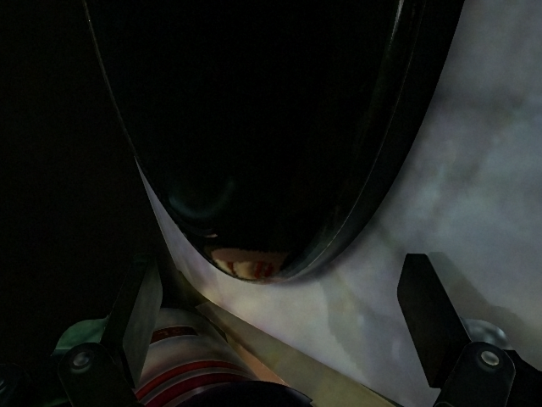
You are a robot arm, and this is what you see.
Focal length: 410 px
(1) What depth does the camera see the point at column 454, row 276 at? Answer in a sentence.
Solution: The camera is 15.2 centimetres from the point at column 454, row 276.
(2) What depth does the camera see the point at column 31, row 91 at? Answer in a sentence.
Solution: The camera is 75.9 centimetres from the point at column 31, row 91.
(3) What depth does the camera see the point at column 122, row 176 at? Answer in a sentence.
Solution: The camera is 82.0 centimetres from the point at column 122, row 176.
(4) What depth does the camera see the point at column 361, row 234 at? Answer in a sentence.
Solution: The camera is 19.0 centimetres from the point at column 361, row 234.
(5) What depth does the camera see the point at column 343, row 348 at? Answer in a sentence.
Solution: The camera is 24.9 centimetres from the point at column 343, row 348.
